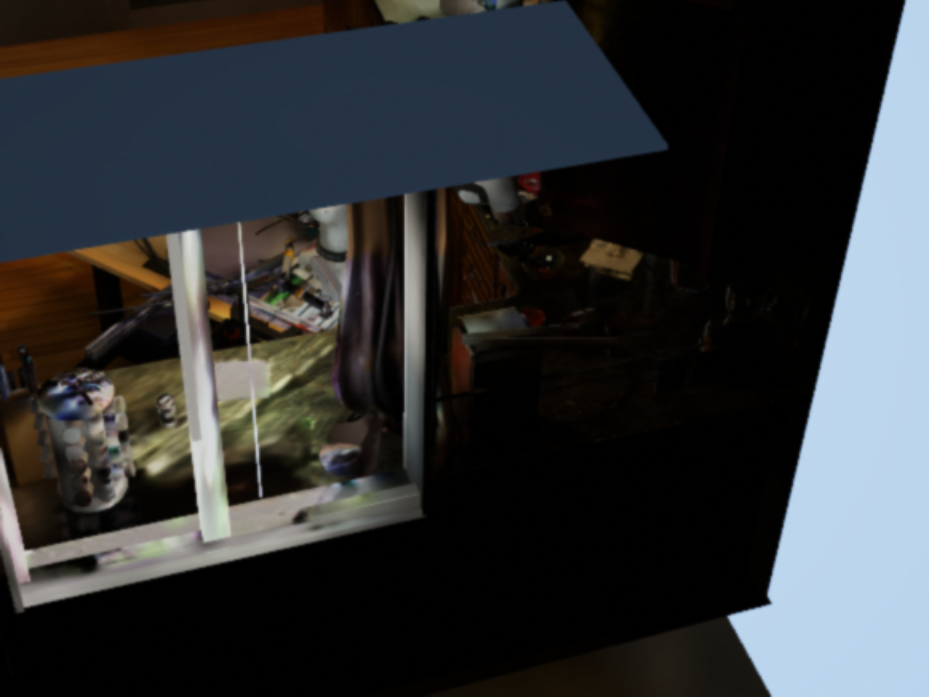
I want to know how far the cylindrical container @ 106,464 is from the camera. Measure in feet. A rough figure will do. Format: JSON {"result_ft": 13}
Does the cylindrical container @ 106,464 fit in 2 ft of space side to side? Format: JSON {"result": true}
